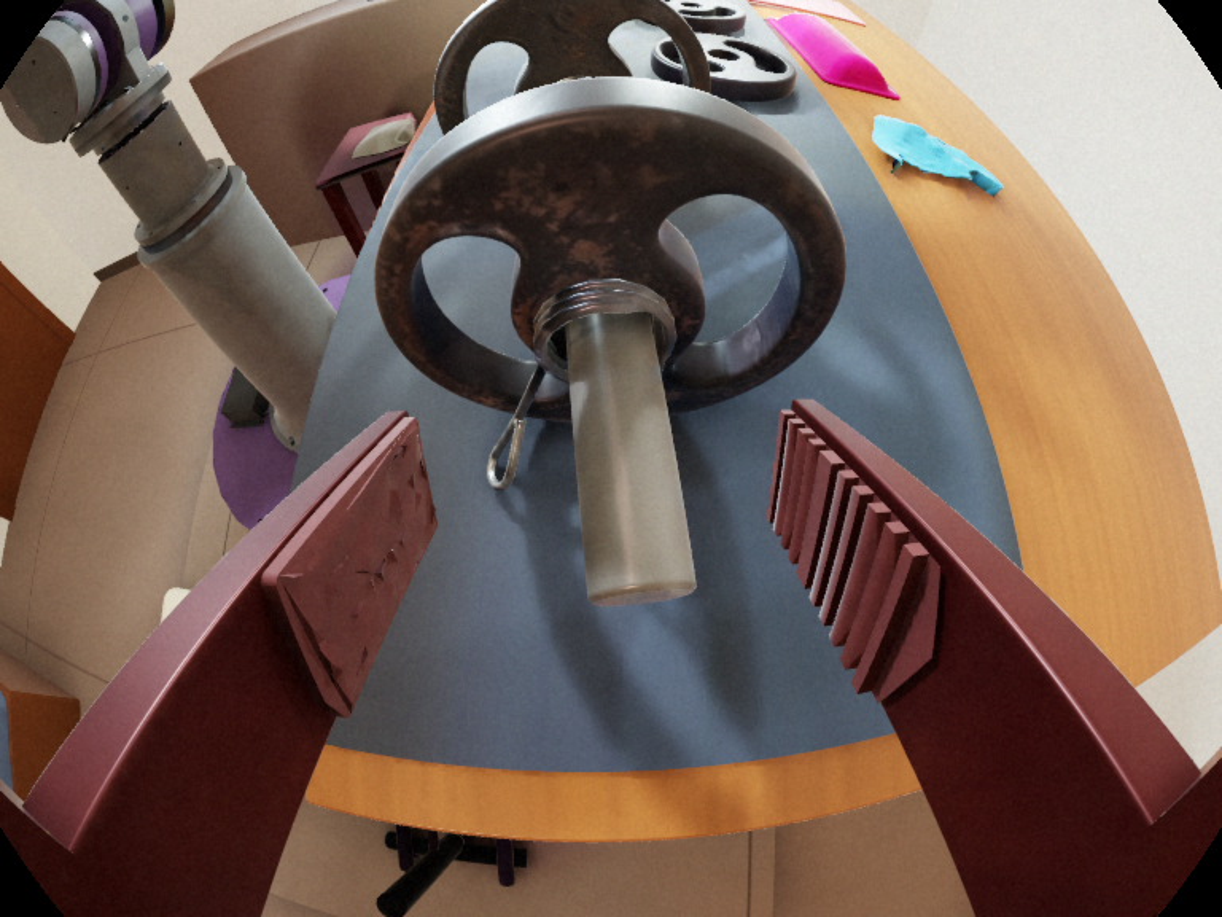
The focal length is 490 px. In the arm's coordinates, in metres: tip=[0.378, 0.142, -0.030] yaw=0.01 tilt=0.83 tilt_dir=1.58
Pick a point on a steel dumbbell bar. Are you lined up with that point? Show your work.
Steel dumbbell bar: pixel (635, 540)
Spot straight below the gripper: (605, 525)
Gap right in the picture ≈ 0.007 m
Gap up in the picture ≈ -0.005 m
Picture right, in the arm's axes = (cos(yaw), sin(yaw)) = (cos(0.01), sin(0.01)) = (1.000, 0.010)
Picture up, in the arm's axes = (-sin(yaw), cos(yaw)) = (-0.010, 1.000)
Move = gap right × picture right + gap up × picture up = 0.007 × (1.000, 0.010) + (-0.005) × (-0.010, 1.000) = (0.007, -0.005) m
Goal = tip + move = (0.378, 0.142) + (0.007, -0.005) = (0.385, 0.137) m
Distance to move = √(0.007² + (-0.005)²) = 0.009 m
Lined up (within 0.02 m)? 0.009 < 0.02, so yes
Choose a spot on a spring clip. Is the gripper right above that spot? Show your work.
Spring clip: pixel (575, 300)
Spot straight below the gripper: (605, 525)
Gap right in the picture ≈ -0.006 m
Gap up in the picture ≈ 0.060 m
Picture right, in the arm's axes = (cos(yaw), sin(yaw)) = (cos(0.01), sin(0.01)) = (1.000, 0.010)
Picture up, in the arm's axes = (-sin(yaw), cos(yaw)) = (-0.010, 1.000)
Move = gap right × picture right + gap up × picture up = -0.006 × (1.000, 0.010) + 0.060 × (-0.010, 1.000) = (-0.007, 0.060) m
Goal = tip + move = (0.378, 0.142) + (-0.007, 0.060) = (0.371, 0.202) m
Distance to move = √((-0.007)² + 0.060²) = 0.060 m
Lined up (within 0.02 m)? 0.060 ≥ 0.02, so no
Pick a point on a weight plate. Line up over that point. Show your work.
Weight plate: pixel (557, 209)
Spot straight below the gripper: (605, 525)
Gap right in the picture ≈ -0.009 m
Gap up in the picture ≈ 0.066 m
Picture right, in the arm's axes = (cos(yaw), sin(yaw)) = (cos(0.01), sin(0.01)) = (1.000, 0.010)
Picture up, in the arm's axes = (-sin(yaw), cos(yaw)) = (-0.010, 1.000)
Move = gap right × picture right + gap up × picture up = -0.009 × (1.000, 0.010) + 0.066 × (-0.010, 1.000) = (-0.010, 0.066) m
Goal = tip + move = (0.378, 0.142) + (-0.010, 0.066) = (0.368, 0.208) m
Distance to move = √((-0.010)² + 0.066²) = 0.067 m
Lined up before moving (within 0.02 m)? 0.067 ≥ 0.02, so no
